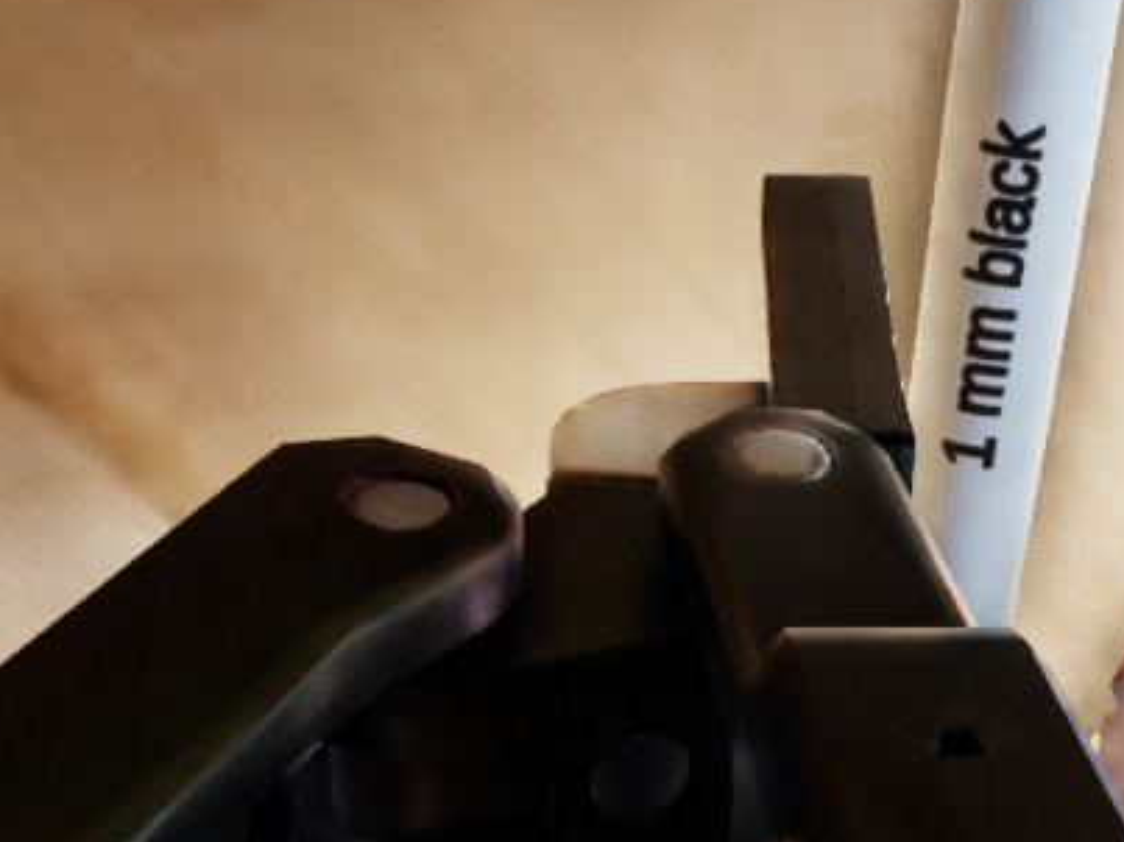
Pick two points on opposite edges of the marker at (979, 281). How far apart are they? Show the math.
Actual size: about 1.2 cm
Edge pixels: (926, 273), (1070, 297)
Size in the image = sqrt((1070 - 926)^2 + (297 - 273)^2) = 146 px
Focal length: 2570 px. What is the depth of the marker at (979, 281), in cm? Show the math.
Distance = focal length * actual size / size in the image = 2570 * 1.2 / 146 = 21.1 cm
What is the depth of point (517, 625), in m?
0.12
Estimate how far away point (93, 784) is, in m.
0.10
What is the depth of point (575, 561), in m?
0.12
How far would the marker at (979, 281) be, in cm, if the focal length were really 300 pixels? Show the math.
Distance = focal length * actual size / size in the image = 300 * 1.2 / 146 = 2.5 cm
